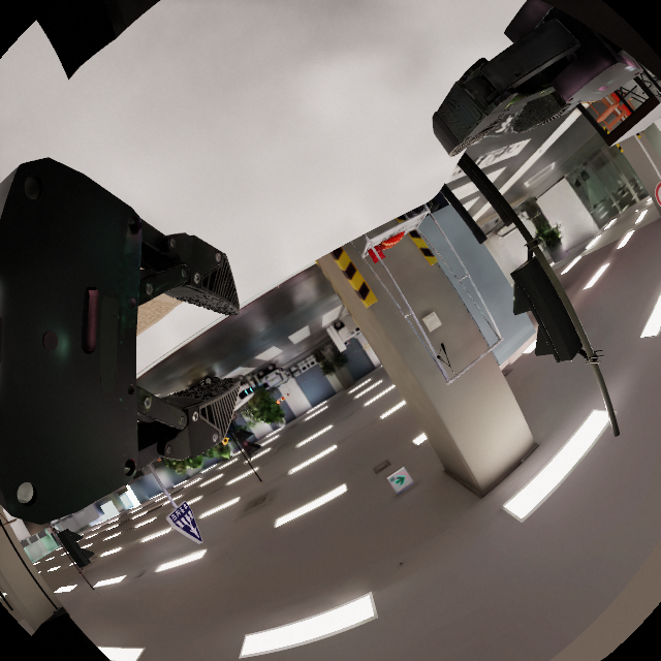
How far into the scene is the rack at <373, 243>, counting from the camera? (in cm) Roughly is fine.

That's 195 centimetres.

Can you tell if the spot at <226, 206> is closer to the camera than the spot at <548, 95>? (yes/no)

No.

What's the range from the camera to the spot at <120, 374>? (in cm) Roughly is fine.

Looks like 6 centimetres.

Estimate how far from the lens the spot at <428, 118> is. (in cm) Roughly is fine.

It's 32 centimetres away.

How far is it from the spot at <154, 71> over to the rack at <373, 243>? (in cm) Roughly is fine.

Estimated: 193 centimetres.

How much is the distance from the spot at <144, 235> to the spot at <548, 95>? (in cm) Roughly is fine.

30 centimetres or so.

